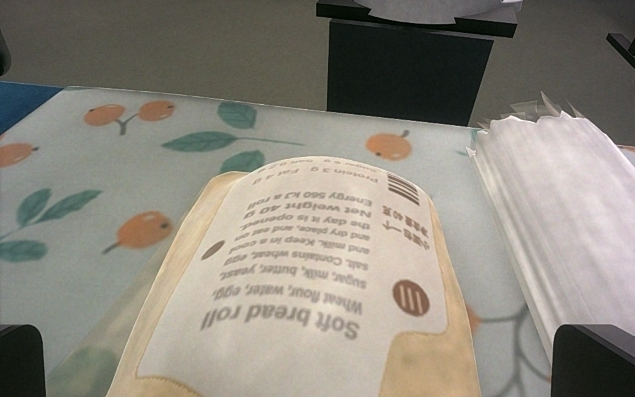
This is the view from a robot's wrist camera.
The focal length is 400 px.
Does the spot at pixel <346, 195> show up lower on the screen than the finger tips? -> No.
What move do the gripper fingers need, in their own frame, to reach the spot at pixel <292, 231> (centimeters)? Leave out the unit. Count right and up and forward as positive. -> -0.3, +2.0, +2.2
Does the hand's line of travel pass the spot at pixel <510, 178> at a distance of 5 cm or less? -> No.
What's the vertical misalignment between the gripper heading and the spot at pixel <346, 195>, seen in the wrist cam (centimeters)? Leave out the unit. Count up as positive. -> +2.8
